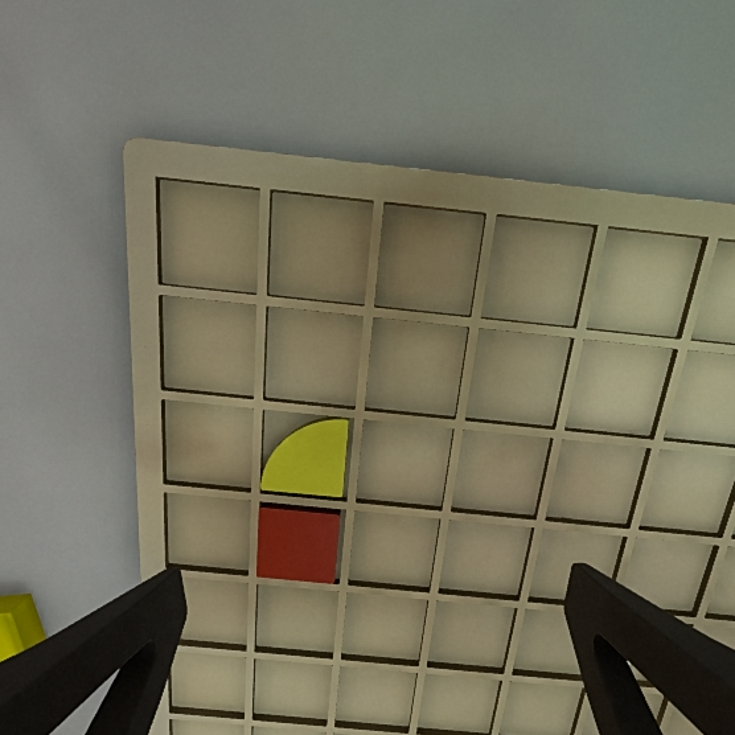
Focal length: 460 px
Q1. left or right for the yellow quarter round tile near 298,462
A1. Left

Q2. left or right for the red square tile near 302,547
A2. Left

Q3. In image space from the wrist cam, does the gripper go up or down toward the yellow quarter round tile near 298,462?
A3. Up

Q4. Forward gap along the tool axis between gripper tips and the red square tile near 302,547?
A4. 33 millimetres

